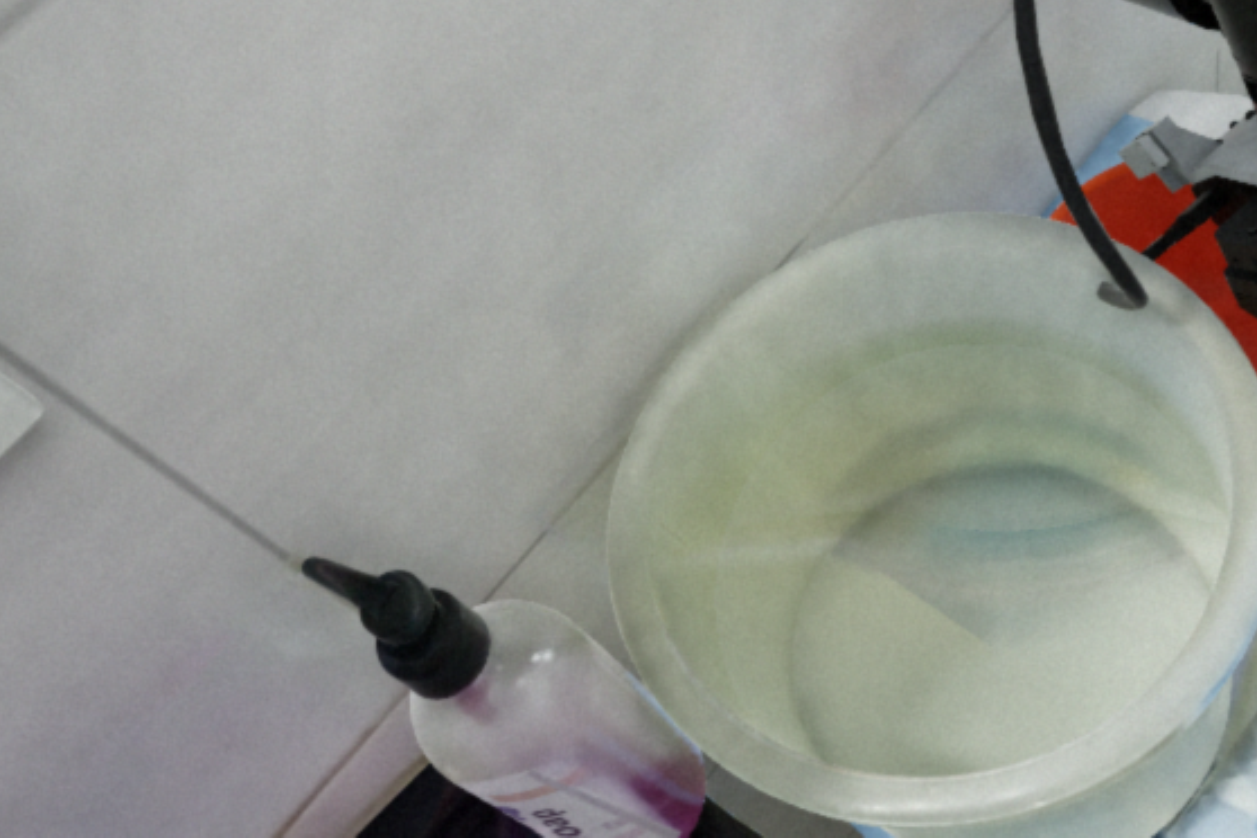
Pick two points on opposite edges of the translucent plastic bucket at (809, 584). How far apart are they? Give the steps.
Actual size ≈ 24.2 cm
Edges: (847, 821), (1048, 218)
Size in pixels = √((1048 − 847)² + (821 − 218)²) = 636 px
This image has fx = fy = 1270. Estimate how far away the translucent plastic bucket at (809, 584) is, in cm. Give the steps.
Depth = focal length × actual size / size in pixels = 1270 × 24.2 / 636 = 48.3 cm
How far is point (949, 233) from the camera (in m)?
0.52
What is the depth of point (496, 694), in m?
0.40
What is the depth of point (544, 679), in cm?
41.0
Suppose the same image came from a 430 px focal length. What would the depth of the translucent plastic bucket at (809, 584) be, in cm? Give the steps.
Depth = focal length × actual size / size in pixels = 430 × 24.2 / 636 = 16.4 cm
